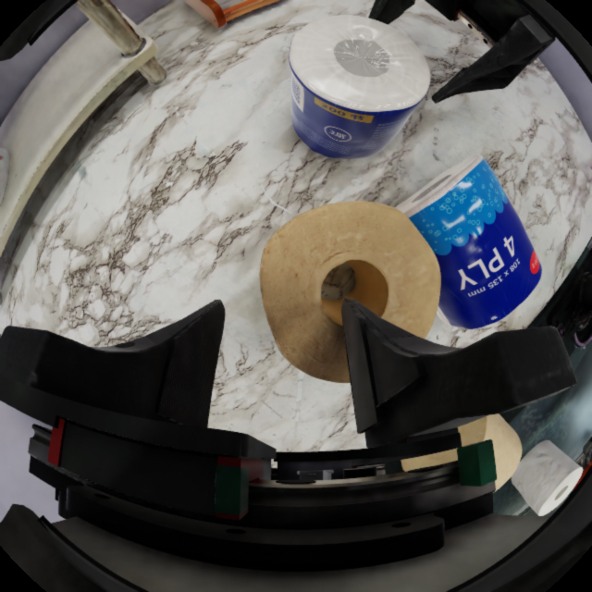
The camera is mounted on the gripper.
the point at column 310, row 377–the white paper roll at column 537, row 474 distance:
449 millimeters
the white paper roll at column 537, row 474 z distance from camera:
241 millimeters
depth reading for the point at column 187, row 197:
246 millimeters
